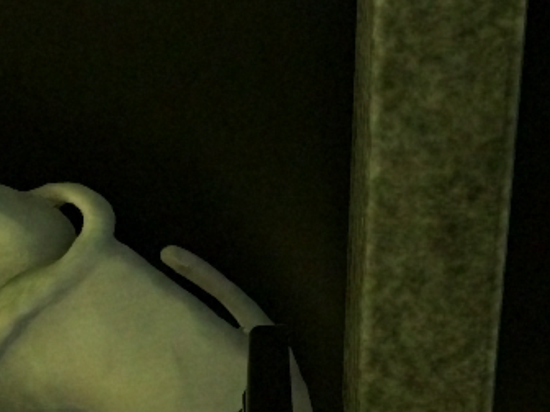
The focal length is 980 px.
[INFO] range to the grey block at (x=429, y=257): 20.6 centimetres
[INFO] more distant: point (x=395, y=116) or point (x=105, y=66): point (x=105, y=66)
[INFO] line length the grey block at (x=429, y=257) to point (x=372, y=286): 1.4 centimetres
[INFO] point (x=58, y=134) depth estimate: 25.5 centimetres
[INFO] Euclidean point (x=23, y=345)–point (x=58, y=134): 5.8 centimetres
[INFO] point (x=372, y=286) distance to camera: 20.8 centimetres
